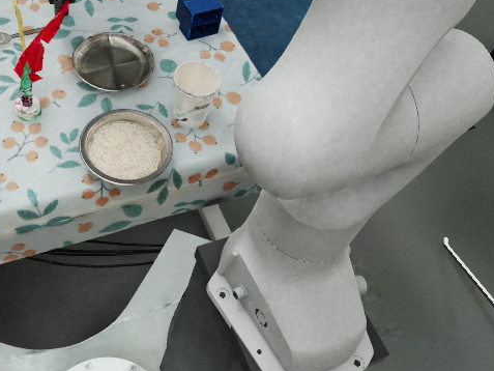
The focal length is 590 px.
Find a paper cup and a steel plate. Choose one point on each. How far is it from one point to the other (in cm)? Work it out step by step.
Paper cup: pixel (198, 78), depth: about 92.4 cm
Steel plate: pixel (125, 57), depth: about 101.2 cm
Offset in the image plane: about 12.7 cm
Depth offset = 101.2 - 92.4 = 8.8 cm
Total distance = sqrt(offset in the image plane^2 + depth offset^2) = sqrt(12.7^2 + 8.8^2) = 15.5 cm
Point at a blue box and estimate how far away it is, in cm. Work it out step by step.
Location: (203, 16)
Edge pixels: (177, 19), (223, 7)
Size in the image = sqrt((223 - 177)^2 + (19 - 7)^2) = 48 px
True size: about 9.0 cm
Distance = focal length * true size / size in the image = 590 * 9.0 / 48 = 110.6 cm
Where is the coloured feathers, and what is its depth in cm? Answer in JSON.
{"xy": [24, 108], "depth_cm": 89.2}
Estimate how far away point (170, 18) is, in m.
1.09
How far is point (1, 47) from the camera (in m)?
0.99
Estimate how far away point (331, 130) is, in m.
0.44
